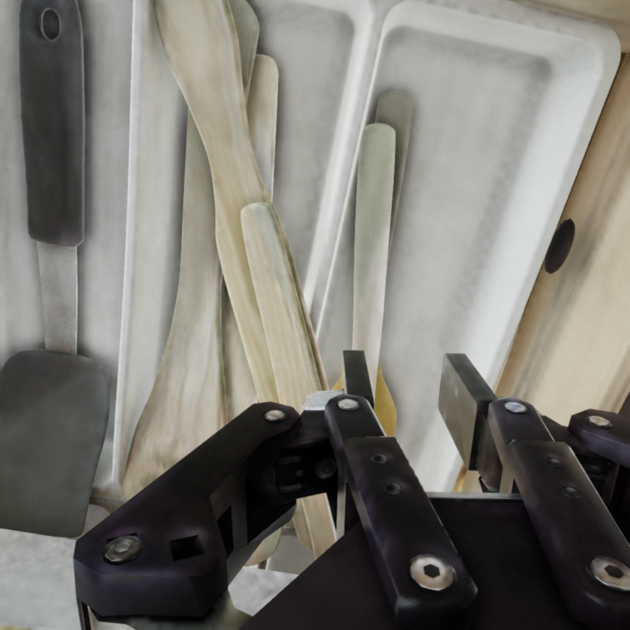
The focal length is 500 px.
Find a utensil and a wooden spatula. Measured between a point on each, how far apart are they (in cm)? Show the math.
Utensil: pixel (377, 139), depth ≈ 24.3 cm
Wooden spatula: pixel (290, 382), depth ≈ 24.8 cm
Offset in the image plane ≈ 12.6 cm
Depth offset = 24.8 − 24.3 = 0.5 cm
Total distance = √(offset in the image plane² + depth offset²) = √(12.6² + 0.5²) = 12.6 cm
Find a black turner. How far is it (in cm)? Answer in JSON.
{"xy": [38, 386], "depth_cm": 28.9}
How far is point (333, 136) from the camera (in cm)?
24.9
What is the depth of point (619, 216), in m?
0.23
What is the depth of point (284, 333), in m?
0.24
